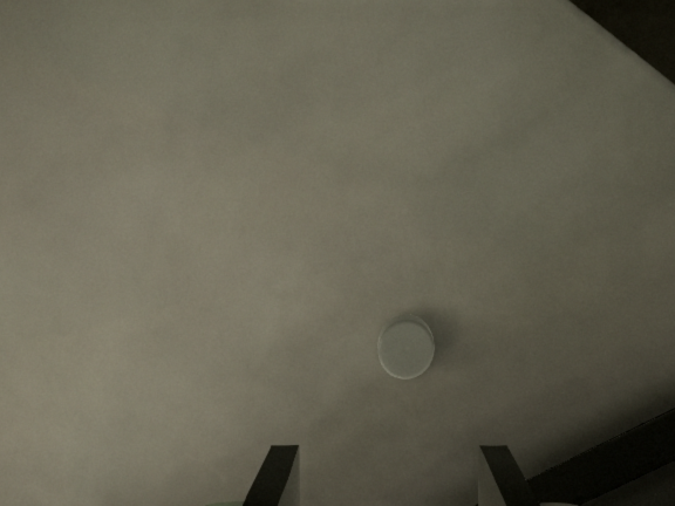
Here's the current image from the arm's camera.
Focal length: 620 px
Query: From where this photo was taken, how far away is the white bottle lid seen at (397, 353) (inches)? Number only.
Result: 11.0
Query: whats closer to the camera the spot at (170, 168) or the spot at (275, 484)
Result: spot at (275, 484)
Query: From where this photo was taken, how far away is the spot at (471, 252) (inches)? Number only.
Result: 10.9
Query: What's the length of the vector from the spot at (171, 280) to the white bottle lid seen at (397, 353) (inches)? Number only.
Result: 4.3
Query: Checking: how far is the spot at (380, 128) from my camera right now (inches)? Number only.
Result: 10.7
Query: Please determine how far apart the spot at (471, 252) and the spot at (673, 254) are. Measure in inches. Number only.
Result: 3.6
Query: Range to the spot at (468, 308) (inches)? Number only.
Result: 11.1
Query: How far back from the lens is the spot at (171, 280) (inches)? Number only.
Result: 11.5
